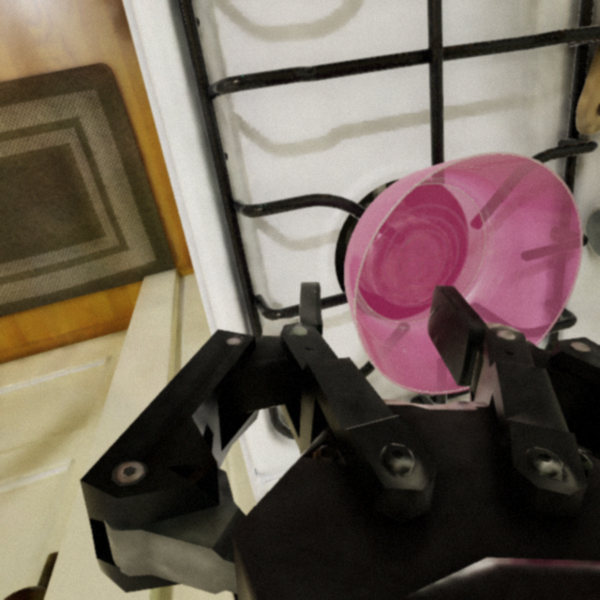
The burner grate at <547, 39> — how much sideways and how much up or down to line up? (in mm)
Right: 99mm / up: 103mm
The surface at <555, 1> is the target. How far do I shift sideways and vertically to align? (in mm)
Right: 124mm / up: 128mm
As seen by the hand camera, should the hand move up or down to line up on the surface at <352, 149>?
Up
Should the TCP slide left or right to align with the surface at <186, 223>?
Left
how much further forward from the gripper tips to the burner grate at <547, 39>
(in mm)
100mm
How far away from the viewer does the surface at <186, 223> sit? (in mm)
263mm
